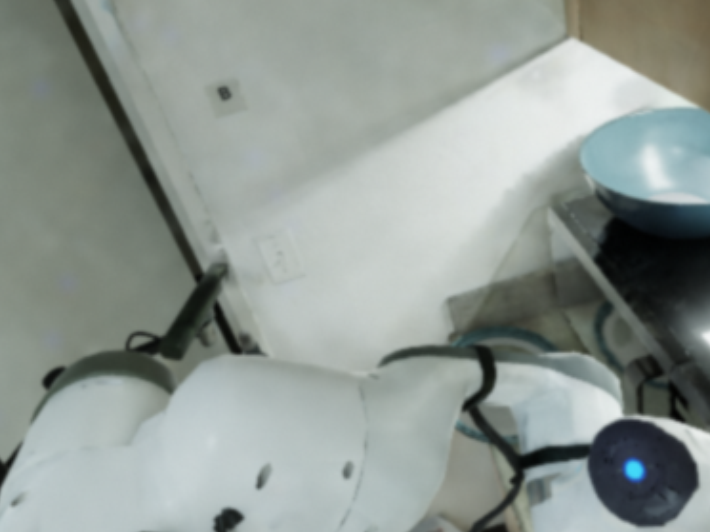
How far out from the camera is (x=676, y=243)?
0.910 m

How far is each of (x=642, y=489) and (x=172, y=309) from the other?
71.18 inches

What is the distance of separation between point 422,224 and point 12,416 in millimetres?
1297

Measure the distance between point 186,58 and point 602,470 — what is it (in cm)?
74.5

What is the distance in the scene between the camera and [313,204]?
102.8 cm

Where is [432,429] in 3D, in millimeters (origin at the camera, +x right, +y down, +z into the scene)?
(54, 107, 420)

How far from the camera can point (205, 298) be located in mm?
874

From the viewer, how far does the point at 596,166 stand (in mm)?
989

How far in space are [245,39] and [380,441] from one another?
0.660 meters

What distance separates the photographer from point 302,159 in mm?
968

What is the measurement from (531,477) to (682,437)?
0.476ft

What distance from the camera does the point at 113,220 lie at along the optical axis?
1.767m

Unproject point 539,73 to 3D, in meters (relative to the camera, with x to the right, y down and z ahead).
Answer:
(0.317, -0.333, 0.928)

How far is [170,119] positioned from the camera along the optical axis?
892 mm

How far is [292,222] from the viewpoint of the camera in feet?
3.427

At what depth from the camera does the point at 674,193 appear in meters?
0.991

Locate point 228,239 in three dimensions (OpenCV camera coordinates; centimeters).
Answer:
(-22.8, -5.8, 104.8)

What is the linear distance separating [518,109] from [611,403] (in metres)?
0.584
